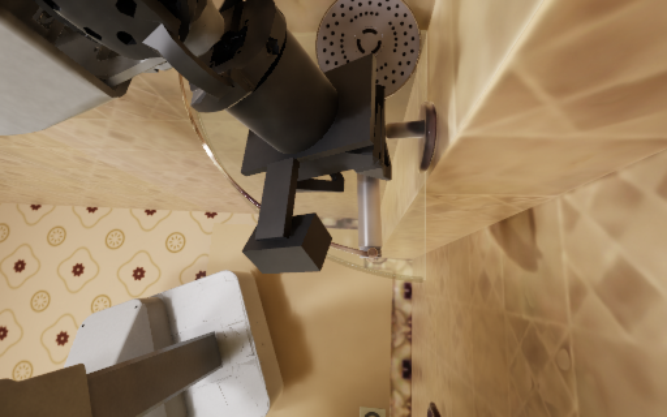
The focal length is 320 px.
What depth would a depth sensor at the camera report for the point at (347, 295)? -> about 1.334 m
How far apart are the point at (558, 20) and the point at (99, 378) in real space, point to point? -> about 0.826 m
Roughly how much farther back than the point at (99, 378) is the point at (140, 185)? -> about 0.463 m
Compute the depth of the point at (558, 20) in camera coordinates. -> about 0.123 m
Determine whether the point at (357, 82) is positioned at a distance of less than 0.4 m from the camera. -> yes
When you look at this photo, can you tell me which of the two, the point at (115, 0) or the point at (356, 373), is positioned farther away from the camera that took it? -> the point at (356, 373)
